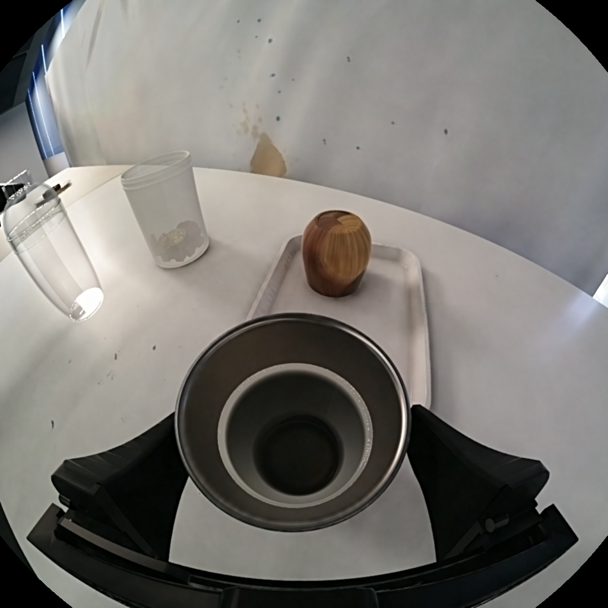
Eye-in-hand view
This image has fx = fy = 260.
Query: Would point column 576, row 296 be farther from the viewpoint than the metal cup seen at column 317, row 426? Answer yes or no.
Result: yes
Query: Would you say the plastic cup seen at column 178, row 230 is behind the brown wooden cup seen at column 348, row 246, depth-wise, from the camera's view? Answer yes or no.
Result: yes
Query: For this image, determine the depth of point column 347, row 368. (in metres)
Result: 0.127 m
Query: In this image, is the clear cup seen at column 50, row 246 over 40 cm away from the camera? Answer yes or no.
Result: no
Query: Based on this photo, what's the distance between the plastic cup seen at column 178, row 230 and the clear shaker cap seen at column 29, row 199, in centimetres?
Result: 19.7 cm
